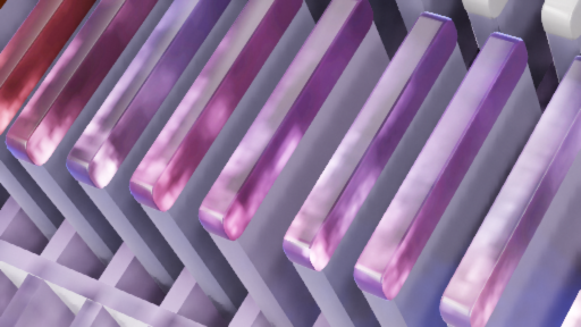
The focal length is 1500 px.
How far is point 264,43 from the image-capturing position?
40.7 centimetres

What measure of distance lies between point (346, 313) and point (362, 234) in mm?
22

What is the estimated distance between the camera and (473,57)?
444 mm

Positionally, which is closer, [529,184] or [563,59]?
[529,184]

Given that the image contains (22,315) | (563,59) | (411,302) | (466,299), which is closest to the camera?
(466,299)

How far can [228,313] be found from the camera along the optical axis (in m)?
0.439

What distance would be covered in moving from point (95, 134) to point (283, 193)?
5.3cm

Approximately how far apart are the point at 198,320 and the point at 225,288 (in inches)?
0.63

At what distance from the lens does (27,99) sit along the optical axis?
431 mm

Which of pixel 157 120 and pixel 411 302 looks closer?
pixel 411 302

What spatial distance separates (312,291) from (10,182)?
4.27 inches

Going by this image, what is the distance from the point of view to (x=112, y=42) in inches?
16.67

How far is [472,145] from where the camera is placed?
0.369m

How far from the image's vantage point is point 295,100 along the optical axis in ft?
1.264

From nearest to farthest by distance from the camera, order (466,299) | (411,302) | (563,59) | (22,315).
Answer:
(466,299) < (411,302) < (563,59) < (22,315)

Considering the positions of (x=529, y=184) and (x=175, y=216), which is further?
(x=175, y=216)

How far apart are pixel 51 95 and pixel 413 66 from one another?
0.102 m

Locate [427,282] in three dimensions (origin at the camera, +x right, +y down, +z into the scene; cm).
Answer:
(3.4, 2.9, 37.1)

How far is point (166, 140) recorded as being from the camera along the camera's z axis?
1.283 ft

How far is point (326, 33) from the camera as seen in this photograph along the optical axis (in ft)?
1.294

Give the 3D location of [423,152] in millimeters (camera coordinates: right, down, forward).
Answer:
(32, -3, 364)

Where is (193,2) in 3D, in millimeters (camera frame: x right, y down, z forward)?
(-27, -45, 415)

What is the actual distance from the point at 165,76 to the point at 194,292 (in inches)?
2.54
